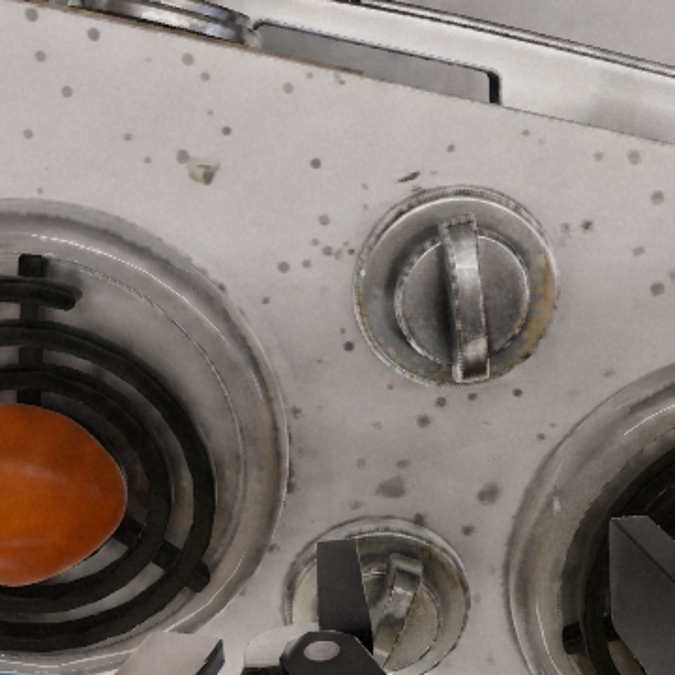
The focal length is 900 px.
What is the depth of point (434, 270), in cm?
22.2
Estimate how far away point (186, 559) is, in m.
0.235
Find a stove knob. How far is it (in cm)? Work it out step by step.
Location: (464, 293)
Edges: (420, 354), (504, 240)
Apparent size = √((504 - 420)² + (354 - 240)²) = 142 px
Real size ≈ 3.5 cm
Distance = focal length · real size / apparent size = 900 · 3.5 / 142 = 22.2 cm
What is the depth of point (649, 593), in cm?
14.5
